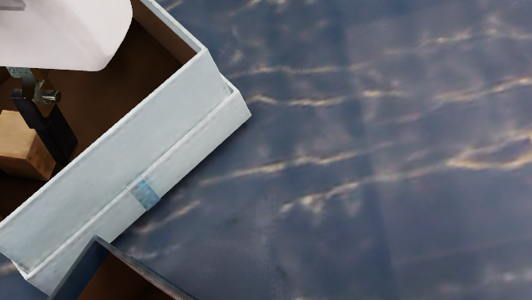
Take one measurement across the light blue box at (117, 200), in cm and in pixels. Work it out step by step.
True size: about 15.2 cm
Edges: (29, 282), (238, 91)
Apparent size = sqrt((238 - 29)^2 + (282 - 91)^2) = 283 px
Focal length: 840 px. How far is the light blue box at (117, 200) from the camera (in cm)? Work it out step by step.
Distance = focal length * true size / apparent size = 840 * 15.2 / 283 = 45.1 cm
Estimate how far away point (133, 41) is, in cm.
53.8
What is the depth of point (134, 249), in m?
0.473
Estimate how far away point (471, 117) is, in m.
0.463
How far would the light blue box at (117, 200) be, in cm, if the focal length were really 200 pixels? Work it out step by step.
Distance = focal length * true size / apparent size = 200 * 15.2 / 283 = 10.7 cm
